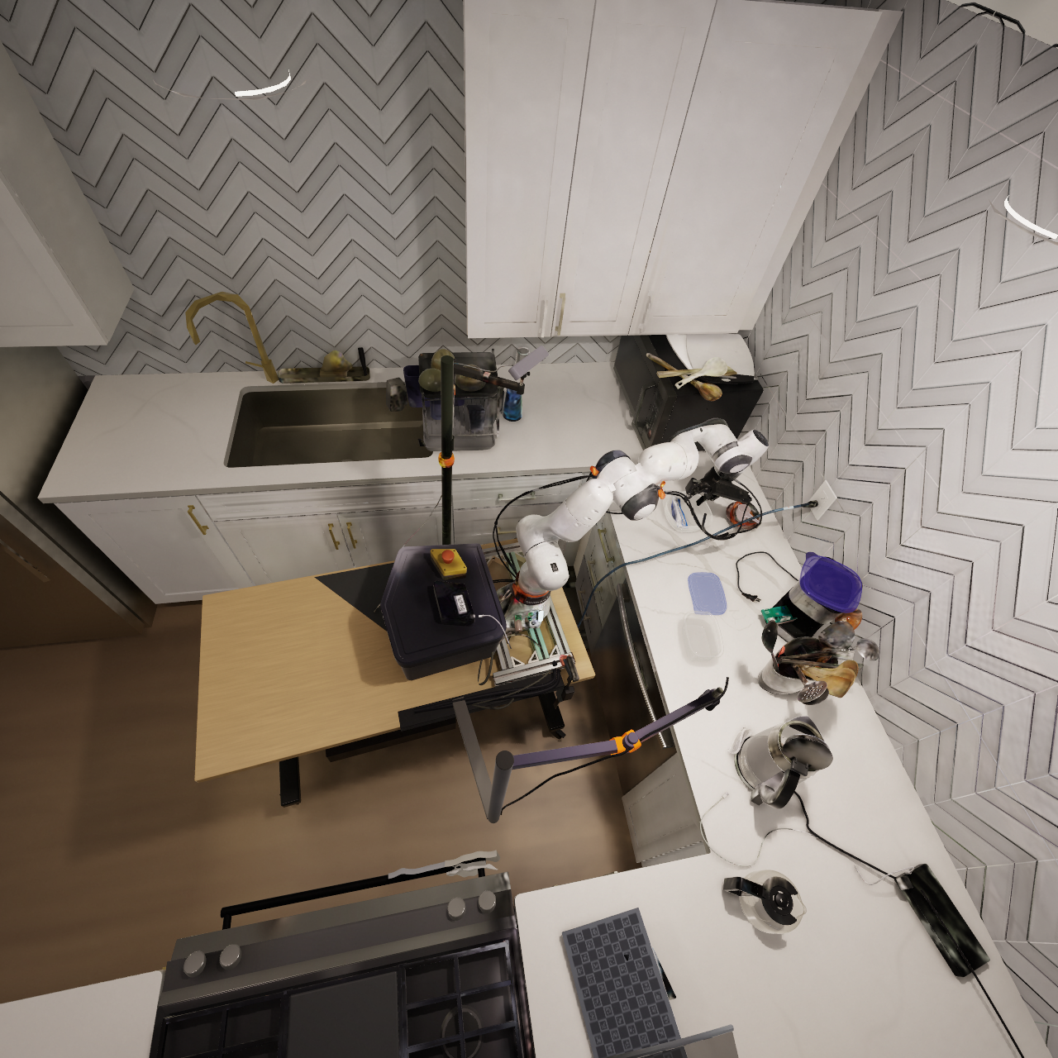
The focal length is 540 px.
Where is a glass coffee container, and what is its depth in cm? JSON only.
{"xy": [773, 911], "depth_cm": 123.7}
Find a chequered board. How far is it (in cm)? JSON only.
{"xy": [614, 992], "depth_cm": 117.2}
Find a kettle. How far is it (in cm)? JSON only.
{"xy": [769, 769], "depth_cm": 136.1}
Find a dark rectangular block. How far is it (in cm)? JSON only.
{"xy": [947, 935], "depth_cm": 129.3}
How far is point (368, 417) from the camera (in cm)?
246.0
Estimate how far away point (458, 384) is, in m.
1.978
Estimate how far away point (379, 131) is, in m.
1.673
